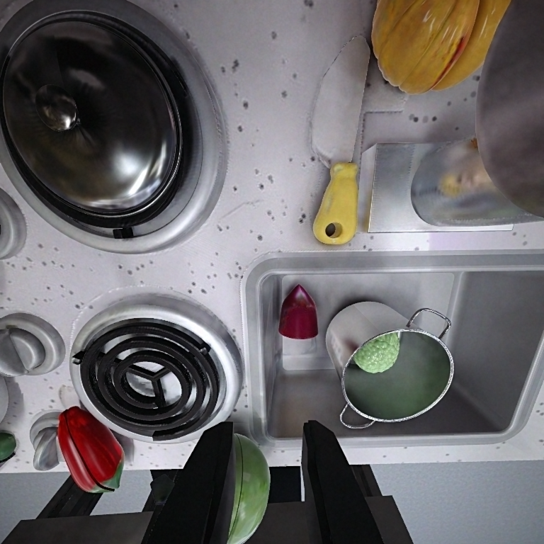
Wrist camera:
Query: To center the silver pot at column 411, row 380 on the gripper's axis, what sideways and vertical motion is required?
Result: Right by 14.1 centimetres and down by 6.3 centimetres
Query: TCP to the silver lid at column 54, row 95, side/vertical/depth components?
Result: Left by 9.0 centimetres, up by 14.4 centimetres and forward by 3.6 centimetres
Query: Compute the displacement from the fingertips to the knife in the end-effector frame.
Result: Right by 3.4 centimetres, up by 14.1 centimetres and forward by 7.3 centimetres
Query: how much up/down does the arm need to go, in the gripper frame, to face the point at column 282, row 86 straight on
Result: Up by 16.9 centimetres
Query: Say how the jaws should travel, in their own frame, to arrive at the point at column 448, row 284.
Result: Right by 19.2 centimetres, up by 2.4 centimetres and forward by 13.7 centimetres
